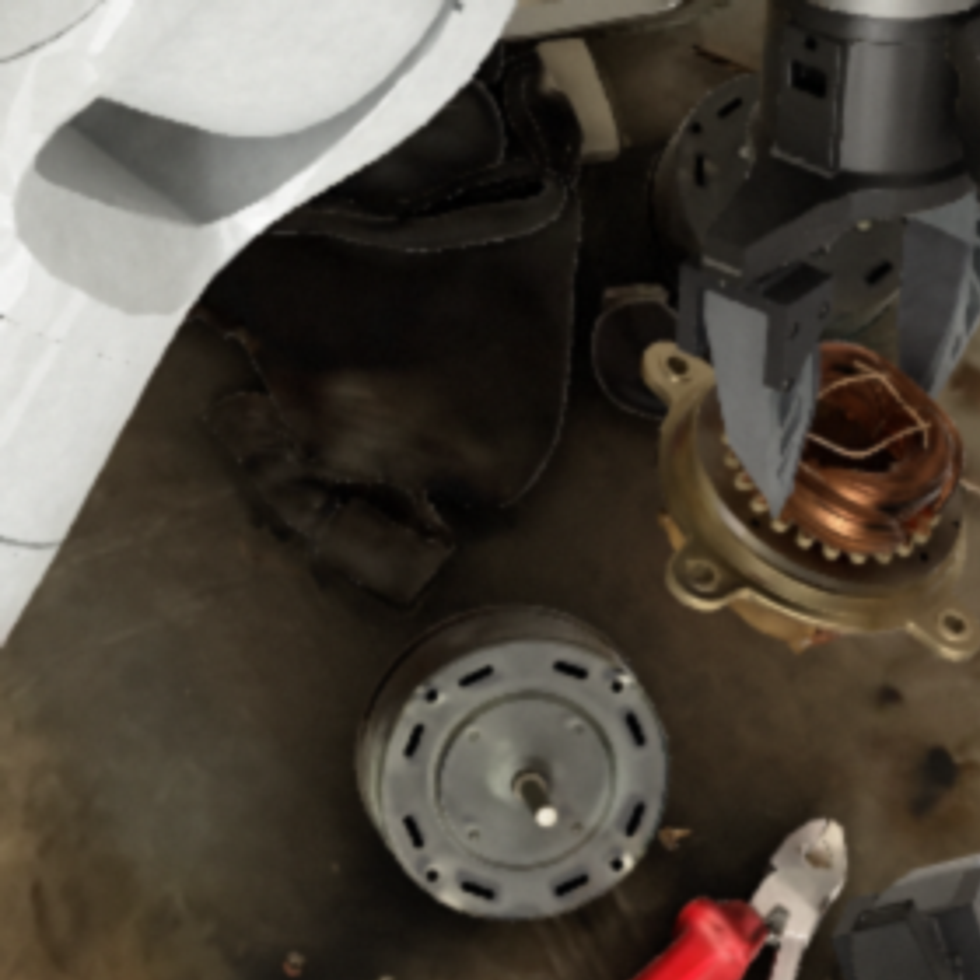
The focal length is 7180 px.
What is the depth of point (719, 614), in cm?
232.4
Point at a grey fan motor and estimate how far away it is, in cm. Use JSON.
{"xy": [477, 726], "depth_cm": 219.6}
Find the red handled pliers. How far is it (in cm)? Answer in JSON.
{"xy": [715, 932], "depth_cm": 223.1}
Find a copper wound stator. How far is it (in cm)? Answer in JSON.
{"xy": [855, 470], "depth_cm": 220.0}
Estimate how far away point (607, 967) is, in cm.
224.1
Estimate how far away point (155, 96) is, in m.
1.51
